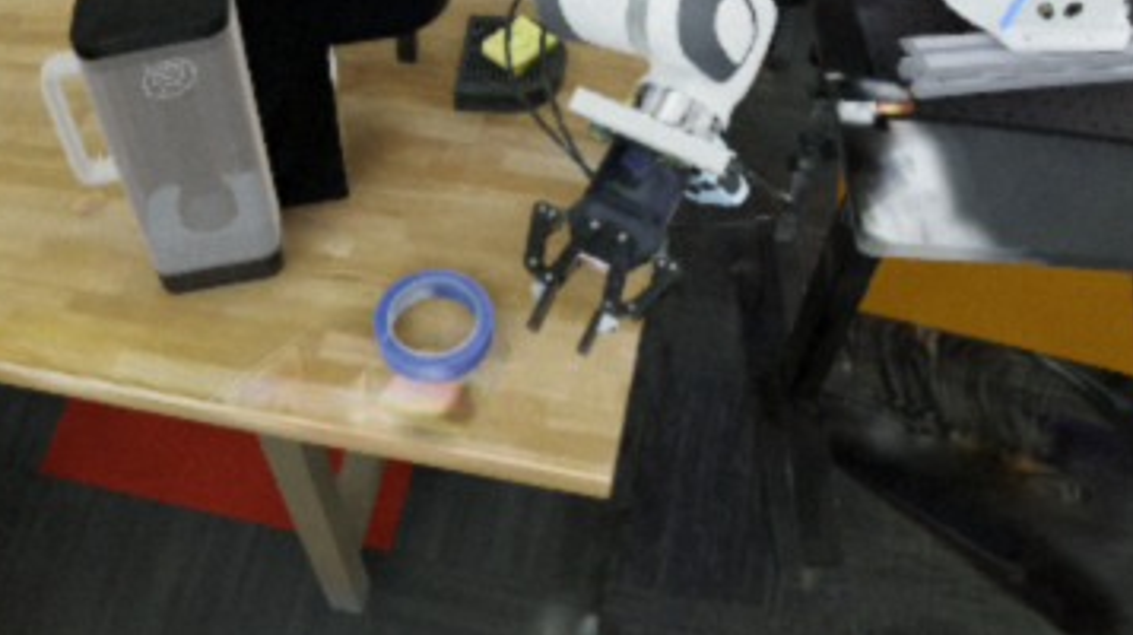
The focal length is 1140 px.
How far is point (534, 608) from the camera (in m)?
1.643
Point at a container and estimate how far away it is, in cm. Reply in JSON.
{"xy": [201, 4], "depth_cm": 70.6}
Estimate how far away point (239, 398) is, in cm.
91.3
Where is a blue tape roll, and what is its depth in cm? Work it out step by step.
Pixel: (395, 300)
Edges: (374, 327), (491, 327)
Size in the image = 491 - 374 = 117 px
True size ≈ 10.2 cm
Distance from the camera = focal length · true size / size in the image = 1140 · 10.2 / 117 = 99.4 cm
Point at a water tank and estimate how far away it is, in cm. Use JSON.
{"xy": [147, 112], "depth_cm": 75.0}
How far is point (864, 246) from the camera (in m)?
1.016
